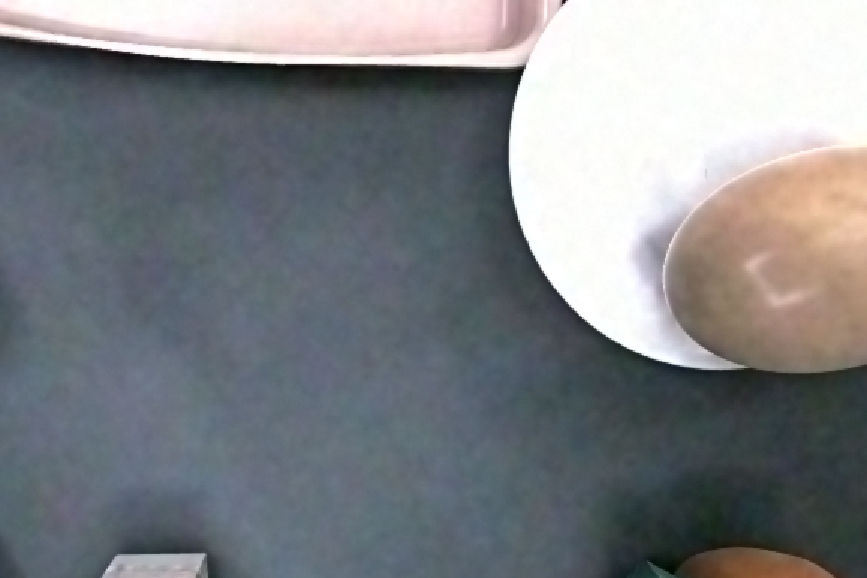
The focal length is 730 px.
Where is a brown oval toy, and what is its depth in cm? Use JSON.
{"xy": [851, 264], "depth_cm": 12.8}
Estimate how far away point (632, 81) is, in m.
0.170
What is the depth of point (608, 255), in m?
0.167
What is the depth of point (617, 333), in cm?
16.2
